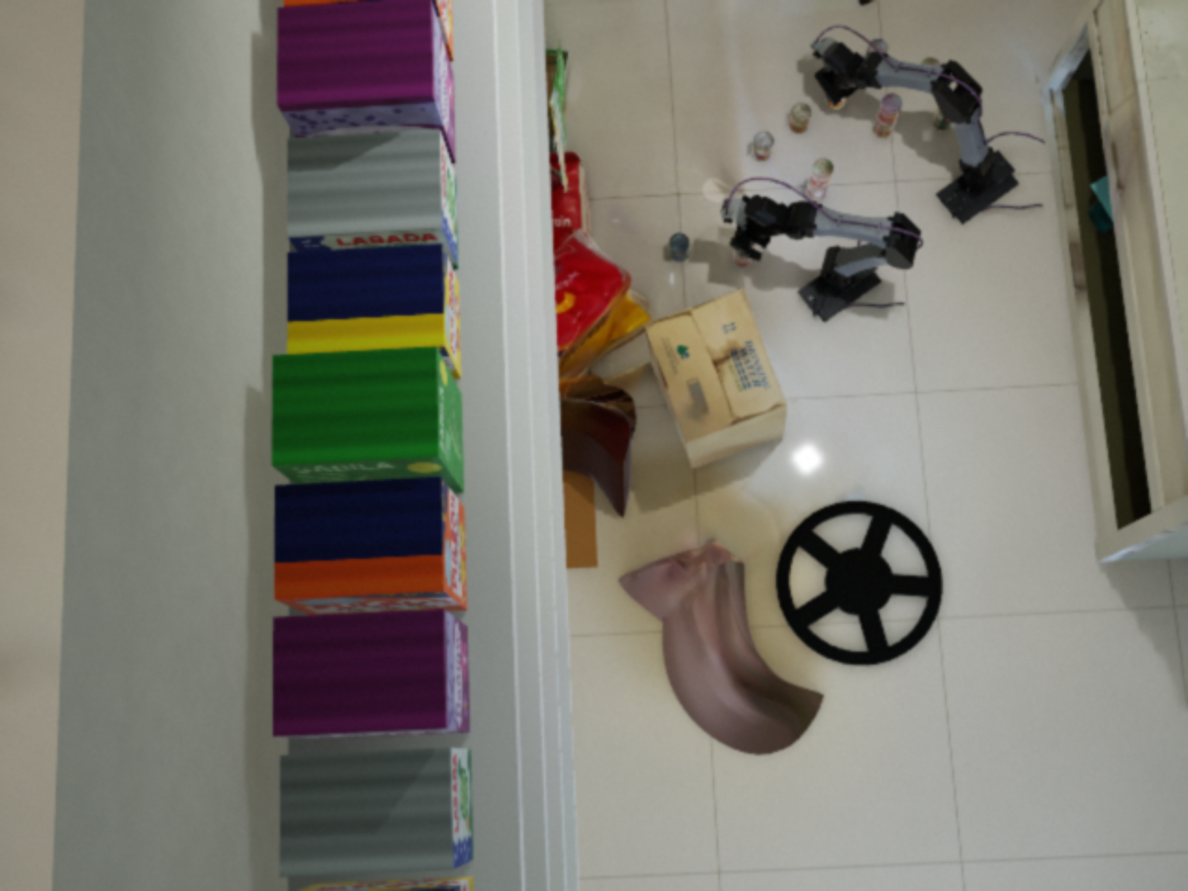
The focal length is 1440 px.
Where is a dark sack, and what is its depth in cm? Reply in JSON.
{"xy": [606, 446], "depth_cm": 348.4}
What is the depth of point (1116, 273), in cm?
368.1
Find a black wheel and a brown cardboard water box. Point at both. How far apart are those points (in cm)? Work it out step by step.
Black wheel: at (847, 585), depth ≈ 359.1 cm
Brown cardboard water box: at (689, 349), depth ≈ 338.5 cm
Gap across the image ≈ 70.6 cm
Depth gap = 359.1 - 338.5 = 20.6 cm
Total distance = √(gap across the image² + depth gap²) = √(70.6² + 20.6²) = 73.5 cm
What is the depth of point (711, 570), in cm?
356.4
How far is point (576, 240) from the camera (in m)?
3.67
